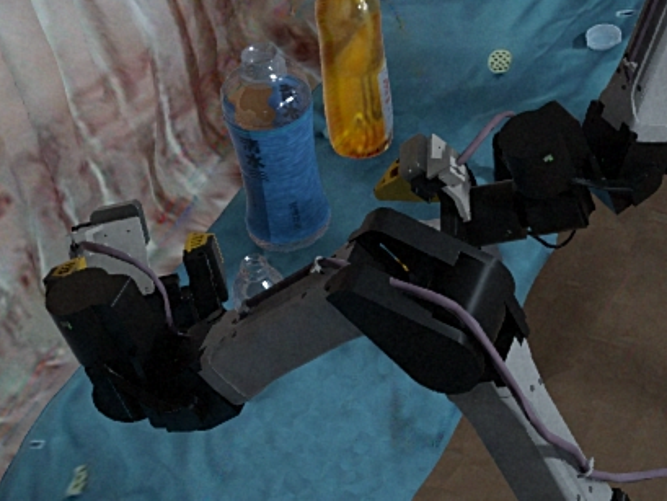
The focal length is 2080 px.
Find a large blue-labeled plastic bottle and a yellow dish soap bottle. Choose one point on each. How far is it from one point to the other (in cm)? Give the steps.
Large blue-labeled plastic bottle: pixel (269, 155), depth ≈ 206.1 cm
Yellow dish soap bottle: pixel (351, 101), depth ≈ 219.7 cm
Offset across the image ≈ 9.5 cm
Depth offset = 219.7 - 206.1 = 13.6 cm
Distance = √(offset across the image² + depth offset²) = √(9.5² + 13.6²) = 16.6 cm
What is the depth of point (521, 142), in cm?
185.0
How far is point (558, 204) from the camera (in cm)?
189.3
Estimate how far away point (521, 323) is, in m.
1.551
